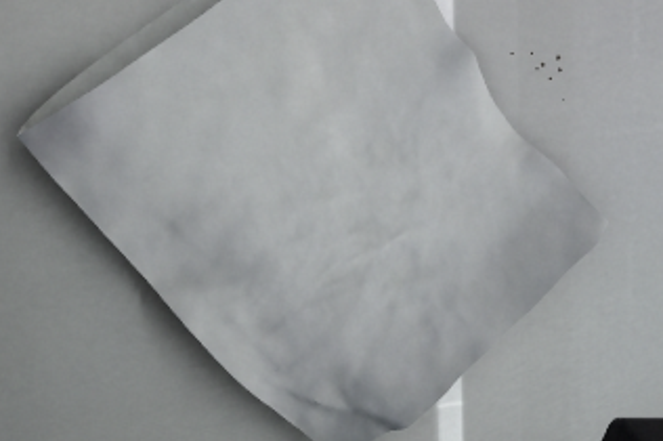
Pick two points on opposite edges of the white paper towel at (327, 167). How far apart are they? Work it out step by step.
Physical size: about 18.3 cm
Opposite edges: (184, 0), (486, 352)
Size in pixels = sqrt((486 - 184)^2 + (352 - 0)^2) = 464 px
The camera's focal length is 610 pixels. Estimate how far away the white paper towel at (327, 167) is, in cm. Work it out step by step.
Distance from the camera = focal length * physical size / size in pixels = 610 * 18.3 / 464 = 24.1 cm
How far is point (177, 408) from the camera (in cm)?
25.9
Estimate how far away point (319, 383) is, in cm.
24.8
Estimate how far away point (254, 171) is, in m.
0.239
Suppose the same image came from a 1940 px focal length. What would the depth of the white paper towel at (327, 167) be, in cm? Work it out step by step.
Distance from the camera = focal length * physical size / size in pixels = 1940 * 18.3 / 464 = 76.5 cm
